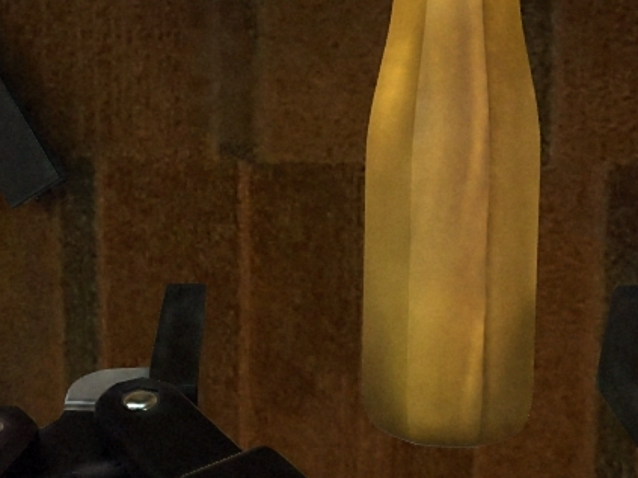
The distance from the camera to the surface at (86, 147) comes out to 1.029 m.
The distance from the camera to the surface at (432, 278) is 0.176 m.
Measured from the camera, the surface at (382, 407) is 0.186 m away.
